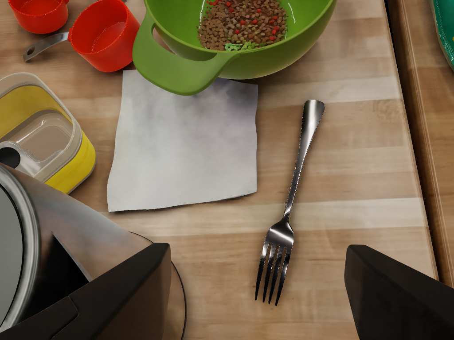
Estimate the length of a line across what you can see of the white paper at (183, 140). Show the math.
True size ≈ 14.5 cm
Opposite edges: (115, 140), (256, 142)
Apparent size = √((256 − 115)² + (142 − 140)²) = 141 px
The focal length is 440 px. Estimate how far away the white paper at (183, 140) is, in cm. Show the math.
Distance from the camera = focal length × true size / apparent size = 440 × 14.5 / 141 = 45.2 cm
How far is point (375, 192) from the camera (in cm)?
40.1
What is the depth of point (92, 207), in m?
0.430
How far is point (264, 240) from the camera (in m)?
0.377
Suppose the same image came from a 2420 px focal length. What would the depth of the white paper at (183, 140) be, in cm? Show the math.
Distance from the camera = focal length × true size / apparent size = 2420 × 14.5 / 141 = 248.9 cm
